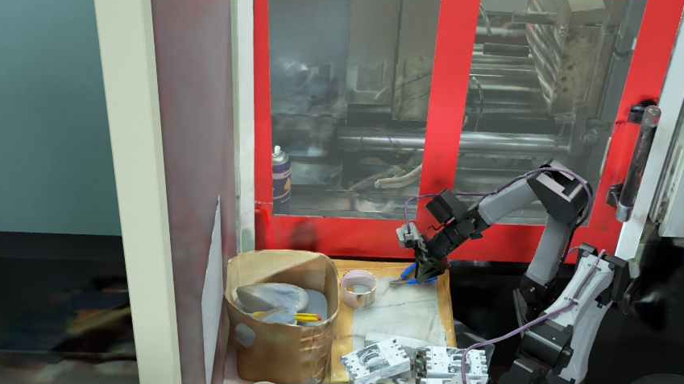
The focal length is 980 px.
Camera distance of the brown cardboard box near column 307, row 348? 2.09 metres.
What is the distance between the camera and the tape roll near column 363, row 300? 2.34 metres.
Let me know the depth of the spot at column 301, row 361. 2.11 metres.
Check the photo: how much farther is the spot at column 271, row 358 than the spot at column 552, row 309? 0.36 metres.
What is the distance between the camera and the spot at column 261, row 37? 2.14 metres.
